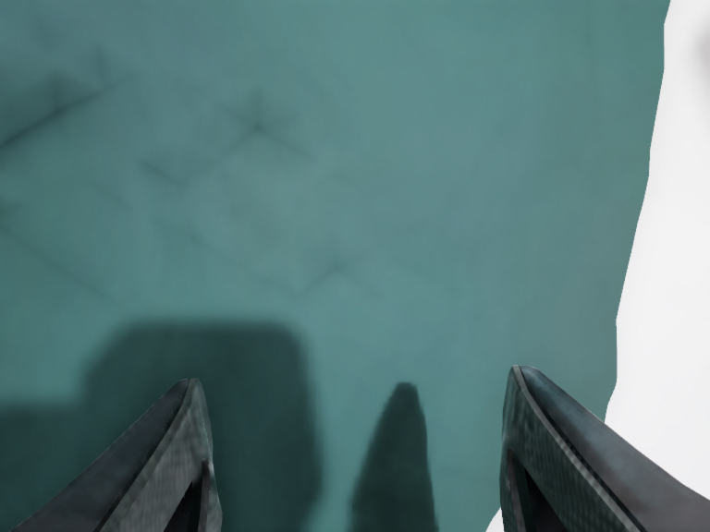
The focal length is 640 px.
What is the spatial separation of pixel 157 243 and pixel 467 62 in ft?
0.271

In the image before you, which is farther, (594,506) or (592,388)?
(592,388)

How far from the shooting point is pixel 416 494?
144 mm

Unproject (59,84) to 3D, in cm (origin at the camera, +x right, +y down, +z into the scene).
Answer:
(-6.8, -4.2, 14.7)

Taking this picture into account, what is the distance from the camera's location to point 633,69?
161mm

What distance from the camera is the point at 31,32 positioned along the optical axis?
0.471 ft

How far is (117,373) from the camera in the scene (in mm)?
137

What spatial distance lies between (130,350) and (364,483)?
5.8cm

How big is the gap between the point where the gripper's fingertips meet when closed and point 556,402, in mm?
31

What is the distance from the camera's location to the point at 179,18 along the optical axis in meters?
0.147

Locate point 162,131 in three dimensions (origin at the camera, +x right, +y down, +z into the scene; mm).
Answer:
(-44, -30, 145)

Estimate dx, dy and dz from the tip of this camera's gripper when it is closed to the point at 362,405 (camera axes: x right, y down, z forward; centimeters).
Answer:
(0.2, 0.9, 4.4)

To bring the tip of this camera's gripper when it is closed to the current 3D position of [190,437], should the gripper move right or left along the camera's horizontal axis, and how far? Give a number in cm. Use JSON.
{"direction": "left", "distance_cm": 2.2}

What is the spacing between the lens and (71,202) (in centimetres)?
14.9

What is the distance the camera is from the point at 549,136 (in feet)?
0.508

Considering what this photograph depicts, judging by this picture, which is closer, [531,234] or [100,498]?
[100,498]

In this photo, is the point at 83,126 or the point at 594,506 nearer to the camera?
the point at 594,506

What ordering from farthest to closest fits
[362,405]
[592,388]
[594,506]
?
[592,388], [362,405], [594,506]

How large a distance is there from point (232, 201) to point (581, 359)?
0.318ft

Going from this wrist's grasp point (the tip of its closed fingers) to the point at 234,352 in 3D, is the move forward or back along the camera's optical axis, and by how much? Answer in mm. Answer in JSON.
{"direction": "forward", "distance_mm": 45}

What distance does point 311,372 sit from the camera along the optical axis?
145 millimetres

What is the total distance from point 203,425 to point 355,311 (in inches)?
2.39

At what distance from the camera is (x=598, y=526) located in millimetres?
64

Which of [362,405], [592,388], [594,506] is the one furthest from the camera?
[592,388]

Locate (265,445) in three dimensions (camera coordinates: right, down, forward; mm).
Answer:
(-19, 39, 137)

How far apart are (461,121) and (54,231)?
3.86 inches
